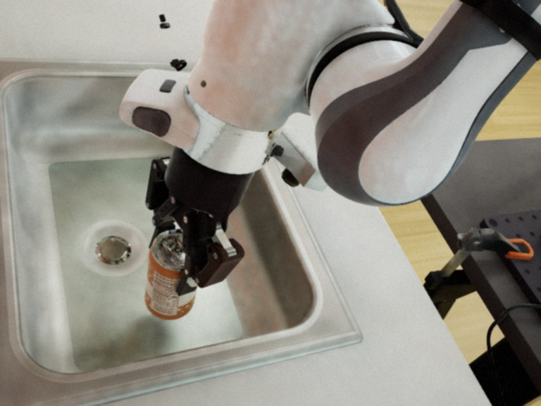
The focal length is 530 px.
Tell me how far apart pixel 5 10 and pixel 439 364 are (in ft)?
2.461

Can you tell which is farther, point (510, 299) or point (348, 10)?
point (510, 299)

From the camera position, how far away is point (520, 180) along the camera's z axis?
787mm

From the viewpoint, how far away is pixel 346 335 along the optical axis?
557mm

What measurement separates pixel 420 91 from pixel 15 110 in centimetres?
57.8

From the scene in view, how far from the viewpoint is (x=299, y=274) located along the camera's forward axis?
612mm

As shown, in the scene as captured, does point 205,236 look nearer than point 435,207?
Yes

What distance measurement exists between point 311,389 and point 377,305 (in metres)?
0.137

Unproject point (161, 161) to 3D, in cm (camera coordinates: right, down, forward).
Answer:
(-11.0, -4.2, 53.0)

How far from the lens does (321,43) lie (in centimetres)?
37.9

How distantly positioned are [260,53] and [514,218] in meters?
0.497

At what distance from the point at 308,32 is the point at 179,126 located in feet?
0.411

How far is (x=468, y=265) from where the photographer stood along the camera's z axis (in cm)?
66.3

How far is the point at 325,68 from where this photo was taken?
1.236ft

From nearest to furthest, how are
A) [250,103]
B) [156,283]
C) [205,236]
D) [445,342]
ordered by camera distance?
1. [250,103]
2. [205,236]
3. [156,283]
4. [445,342]

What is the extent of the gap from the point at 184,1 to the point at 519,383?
0.789m

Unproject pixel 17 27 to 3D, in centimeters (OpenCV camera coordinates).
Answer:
(-35.8, -24.8, 74.2)

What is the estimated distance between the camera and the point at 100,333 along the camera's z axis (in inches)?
23.84

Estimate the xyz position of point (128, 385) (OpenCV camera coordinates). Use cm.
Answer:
(-12.5, 16.0, 46.2)

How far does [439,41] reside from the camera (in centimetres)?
30.2

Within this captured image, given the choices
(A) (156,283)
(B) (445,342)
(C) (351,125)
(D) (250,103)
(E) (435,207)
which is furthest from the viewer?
(E) (435,207)

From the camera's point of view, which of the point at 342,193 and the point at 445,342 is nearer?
the point at 342,193

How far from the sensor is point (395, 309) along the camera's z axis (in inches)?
23.76
